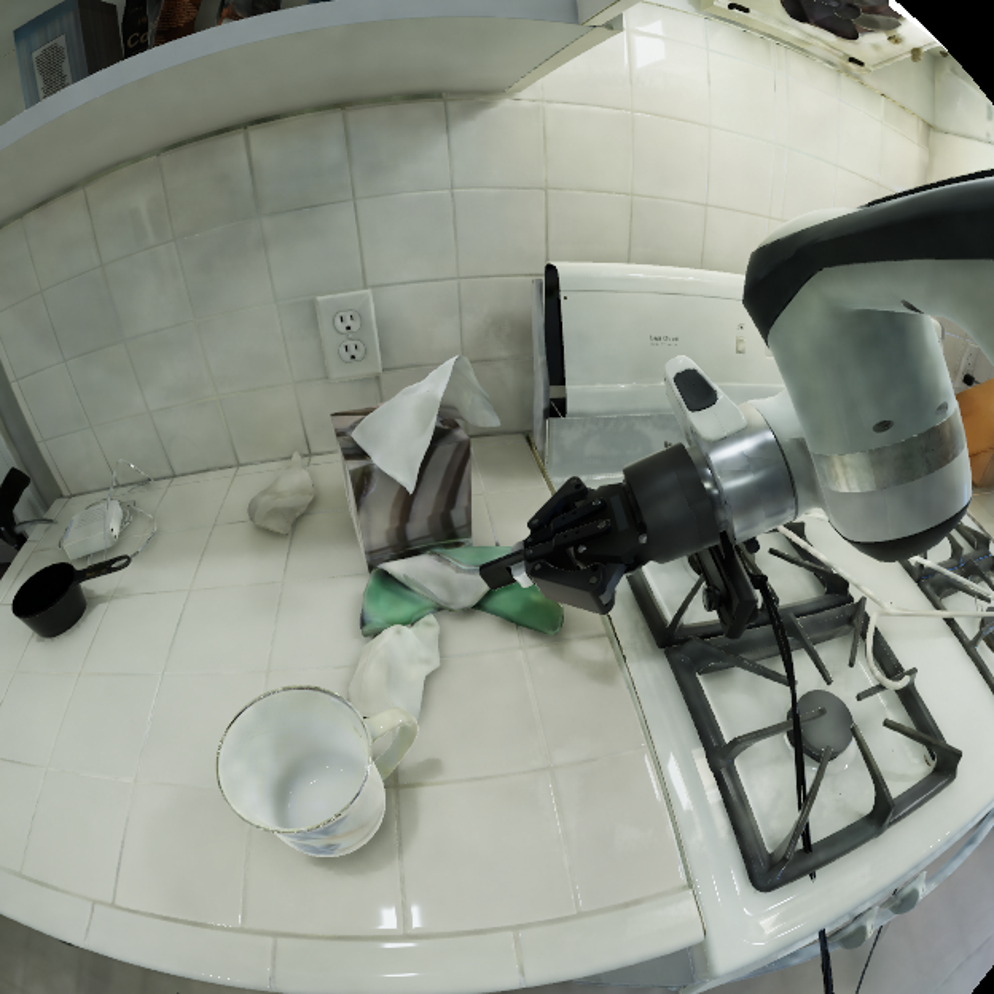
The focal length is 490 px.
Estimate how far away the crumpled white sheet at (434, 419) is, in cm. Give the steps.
Actual size ≈ 10.7 cm
Opposite edges: (375, 465), (479, 384)
Size in the image = √((479 - 375)² + (465 - 384)²) = 132 px
Distance from the camera = focal length × actual size / size in the image = 490 × 10.7 / 132 = 39.7 cm
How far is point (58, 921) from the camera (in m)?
0.212
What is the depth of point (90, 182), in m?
0.380
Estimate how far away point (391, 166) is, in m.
0.432
